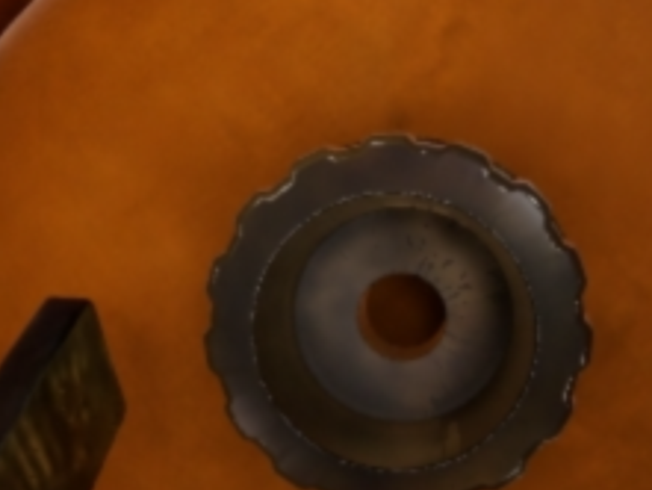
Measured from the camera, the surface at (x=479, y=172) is nine centimetres away.
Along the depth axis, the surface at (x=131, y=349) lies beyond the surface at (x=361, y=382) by two centimetres.
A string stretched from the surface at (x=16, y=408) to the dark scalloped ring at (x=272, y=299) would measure five centimetres.
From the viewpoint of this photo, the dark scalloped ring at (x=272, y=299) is ten centimetres away.
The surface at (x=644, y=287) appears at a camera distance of eleven centimetres.
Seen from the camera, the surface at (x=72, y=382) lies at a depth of eight centimetres.
